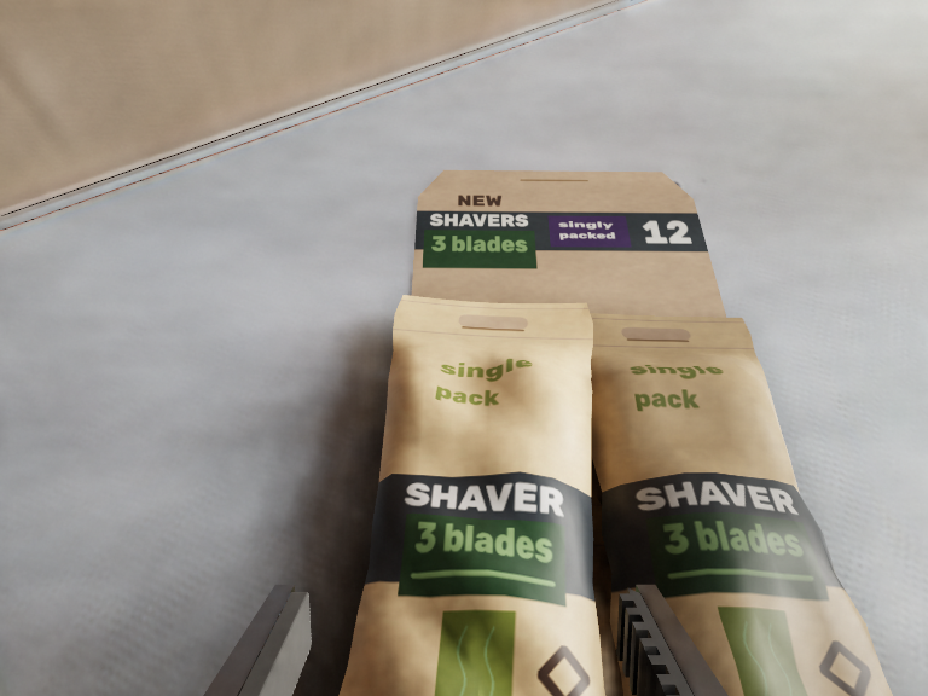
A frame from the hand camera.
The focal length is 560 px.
Query: In the wrist view, how should the gripper be shifted to sit in line with the surface at (5,127)?
Result: Left 0.160 metres; up 0.111 metres
Query: Tell me if the surface at (656,482) is further right than the fingers. True or false?
Result: True
Query: So if I just push forward from here, do I pass within 0.026 metres of the surface at (423,557)? True or false?
Result: True
